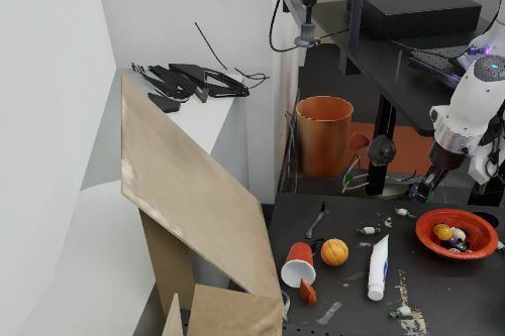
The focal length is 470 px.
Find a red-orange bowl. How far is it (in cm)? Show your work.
Location: (487, 239)
Edges: (417, 235), (496, 235)
Apparent size = 496 - 417 = 79 px
Physical size: about 17.6 cm
Distance from the camera = focal length * physical size / apparent size = 470 * 17.6 / 79 = 104.7 cm
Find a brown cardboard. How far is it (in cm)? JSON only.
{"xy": [208, 195], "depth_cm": 100.1}
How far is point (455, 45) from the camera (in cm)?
160.6
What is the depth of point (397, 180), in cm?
258.2
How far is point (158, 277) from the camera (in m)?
0.875
